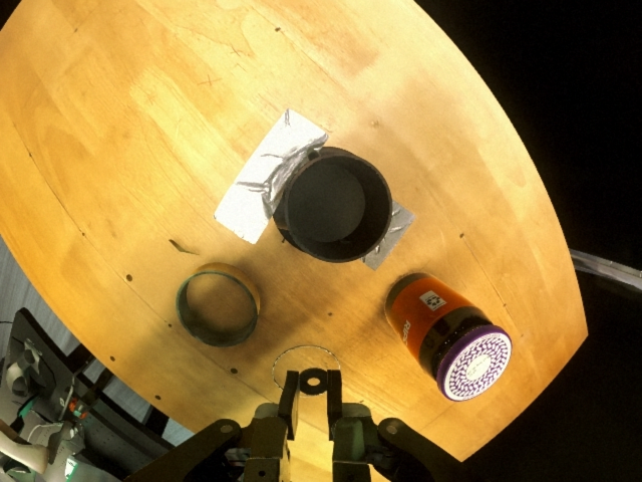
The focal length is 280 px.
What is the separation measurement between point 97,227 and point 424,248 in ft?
1.18

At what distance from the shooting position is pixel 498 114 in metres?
0.26

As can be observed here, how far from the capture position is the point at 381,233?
0.673ft

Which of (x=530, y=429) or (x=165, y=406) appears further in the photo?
(x=530, y=429)

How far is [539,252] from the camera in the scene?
30.9 cm

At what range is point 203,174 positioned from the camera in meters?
0.24

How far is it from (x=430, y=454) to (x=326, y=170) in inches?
9.03

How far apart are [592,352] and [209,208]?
747 mm

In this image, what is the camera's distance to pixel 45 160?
210 millimetres

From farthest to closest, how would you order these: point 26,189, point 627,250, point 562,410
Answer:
point 627,250, point 562,410, point 26,189

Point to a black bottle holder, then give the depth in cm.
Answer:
(345,215), 26.3 cm

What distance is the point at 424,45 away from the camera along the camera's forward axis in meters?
0.24

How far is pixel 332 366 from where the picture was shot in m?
0.30

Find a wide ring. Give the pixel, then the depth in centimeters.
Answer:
(192, 323), 25.9 centimeters

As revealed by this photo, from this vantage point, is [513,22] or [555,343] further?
[555,343]

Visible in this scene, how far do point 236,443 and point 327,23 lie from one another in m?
0.33

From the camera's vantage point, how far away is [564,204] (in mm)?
557

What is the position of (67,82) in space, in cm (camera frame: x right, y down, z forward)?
(-29.8, -18.6, 19.4)

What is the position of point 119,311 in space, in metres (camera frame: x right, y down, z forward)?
(-0.235, 0.083, 0.261)
